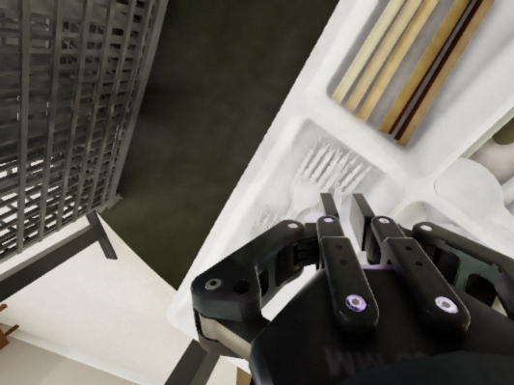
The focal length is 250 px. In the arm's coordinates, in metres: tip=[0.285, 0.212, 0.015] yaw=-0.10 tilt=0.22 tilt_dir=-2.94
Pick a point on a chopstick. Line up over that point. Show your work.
Chopstick: at (475, 9)
Where the gripper would land: (341, 196)
Offset right in the picture ~ 0.063 m
Offset up in the picture ~ 0.115 m
Picture right, in the arm's axes = (cos(yaw), sin(yaw)) = (cos(-0.10), sin(-0.10)) = (0.995, -0.100)
Picture up, in the arm's axes = (-sin(yaw), cos(yaw)) = (0.100, 0.995)
Move = offset right * picture right + offset up * picture up = 0.063 * (0.995, -0.100) + 0.115 * (0.100, 0.995) = (0.074, 0.108) m
Goal = tip + move = (0.285, 0.212) + (0.074, 0.108) = (0.359, 0.320) m
Length of the move = sqrt(0.074**2 + 0.108**2) = 0.131 m
Lined up already (within 0.02 m)? 0.131 >= 0.02, so no
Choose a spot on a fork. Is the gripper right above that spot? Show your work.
Fork: at (307, 157)
Where the gripper would land: (341, 196)
Offset right in the picture ~ -0.030 m
Offset up in the picture ~ 0.021 m
Picture right, in the arm's axes = (cos(yaw), sin(yaw)) = (cos(-0.10), sin(-0.10)) = (0.995, -0.100)
Picture up, in the arm's axes = (-sin(yaw), cos(yaw)) = (0.100, 0.995)
Move = offset right * picture right + offset up * picture up = -0.030 * (0.995, -0.100) + 0.021 * (0.100, 0.995) = (-0.028, 0.024) m
Goal = tip + move = (0.285, 0.212) + (-0.028, 0.024) = (0.257, 0.236) m
Length of the move = sqrt((-0.028)**2 + 0.024**2) = 0.037 m
Lined up (within 0.02 m)? 0.037 >= 0.02, so no
